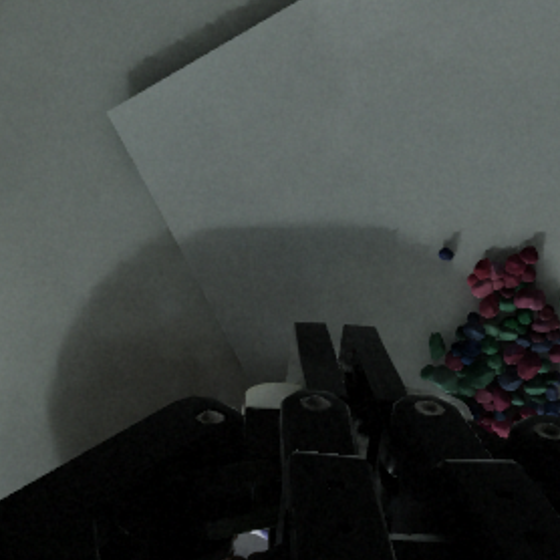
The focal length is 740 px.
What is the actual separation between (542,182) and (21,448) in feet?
0.615

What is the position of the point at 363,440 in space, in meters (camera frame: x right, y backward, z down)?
(0.016, -0.142, 0.031)

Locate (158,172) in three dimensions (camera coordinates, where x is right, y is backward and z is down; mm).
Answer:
(-36, -223, -30)

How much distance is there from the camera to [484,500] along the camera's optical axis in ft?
0.319

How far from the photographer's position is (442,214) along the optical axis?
233 mm

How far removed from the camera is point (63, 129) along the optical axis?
220 millimetres

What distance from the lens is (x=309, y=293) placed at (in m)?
0.237

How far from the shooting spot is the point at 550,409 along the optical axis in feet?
0.818

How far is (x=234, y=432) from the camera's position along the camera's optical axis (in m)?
0.116

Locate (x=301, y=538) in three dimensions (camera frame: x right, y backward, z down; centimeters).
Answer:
(0.3, -8.6, 3.1)

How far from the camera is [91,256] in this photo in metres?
0.231

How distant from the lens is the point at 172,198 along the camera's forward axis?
0.225 meters

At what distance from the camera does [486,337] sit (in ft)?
0.796

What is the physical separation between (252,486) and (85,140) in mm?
136
